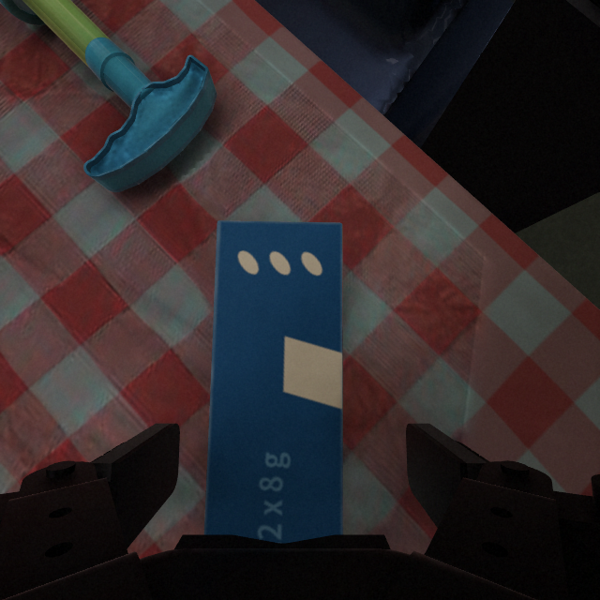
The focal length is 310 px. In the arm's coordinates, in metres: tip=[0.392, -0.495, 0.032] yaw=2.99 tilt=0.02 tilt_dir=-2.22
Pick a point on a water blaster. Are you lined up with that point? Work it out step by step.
Water blaster: at (149, 151)
Spot straight below the gripper: (294, 421)
Error right in the picture ≈ -0.067 m
Error up in the picture ≈ 0.125 m
Picture right, in the arm's axes = (cos(yaw), sin(yaw)) = (cos(2.99), sin(2.99)) = (-0.989, 0.151)
Picture up, in the arm's axes = (-sin(yaw), cos(yaw)) = (-0.151, -0.989)
Move = error right · picture right + error up · picture up = -0.067 · (-0.989, 0.151) + 0.125 · (-0.151, -0.989) = (0.047, -0.134) m
Goal = tip + move = (0.392, -0.495) + (0.047, -0.134) = (0.439, -0.629) m
Length of the move = √(0.047² + (-0.134)²) = 0.142 m
Lined up (within 0.02 m)? 0.142 ≥ 0.02, so no
